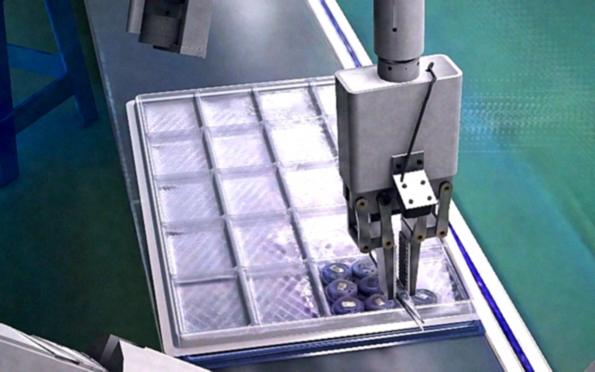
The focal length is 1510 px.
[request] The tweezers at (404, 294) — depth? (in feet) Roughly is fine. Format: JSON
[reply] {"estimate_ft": 4}
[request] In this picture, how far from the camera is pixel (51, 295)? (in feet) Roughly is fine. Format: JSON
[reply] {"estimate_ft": 9}
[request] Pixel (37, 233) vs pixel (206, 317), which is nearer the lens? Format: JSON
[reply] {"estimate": "pixel (206, 317)"}
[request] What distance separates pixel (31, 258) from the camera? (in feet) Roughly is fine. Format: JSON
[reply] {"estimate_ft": 10}
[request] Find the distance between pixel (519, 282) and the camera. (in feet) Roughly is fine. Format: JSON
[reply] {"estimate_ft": 5}
